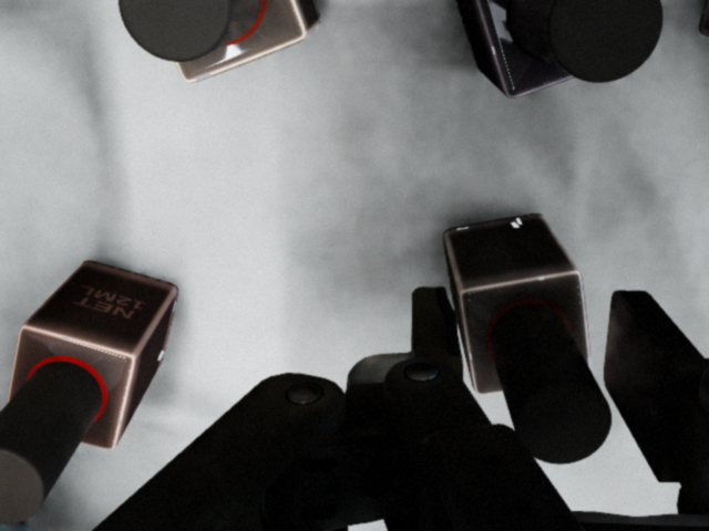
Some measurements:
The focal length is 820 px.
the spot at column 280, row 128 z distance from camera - 208 mm
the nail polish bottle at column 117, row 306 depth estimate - 198 mm
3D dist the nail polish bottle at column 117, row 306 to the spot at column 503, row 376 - 96 mm
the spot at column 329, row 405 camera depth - 115 mm
